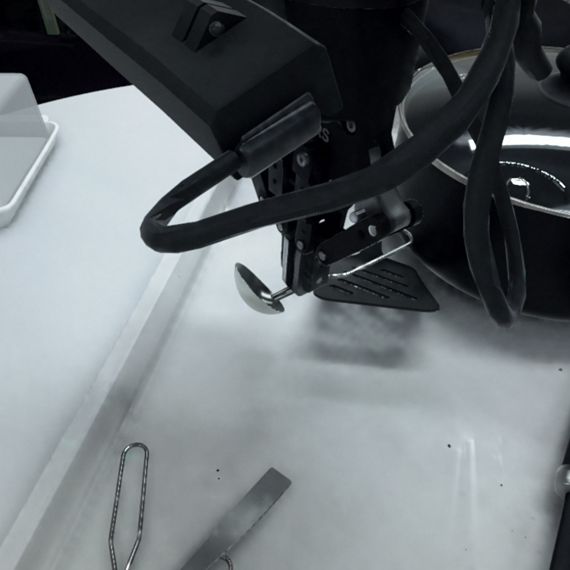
Relative to the camera, the small metal utensil at (249, 280) sits at a depth of 13 inches.
From the lens, the wire handled utensil at (131, 555) is about 11 inches away.
The range from the camera to the plastic container at (53, 128) is 23 inches.
Between the surface at (218, 373) and the surface at (27, 179), the one that comes first in depth is the surface at (218, 373).
Of the surface at (234, 15) and the surface at (563, 470), nearest the camera position is the surface at (234, 15).
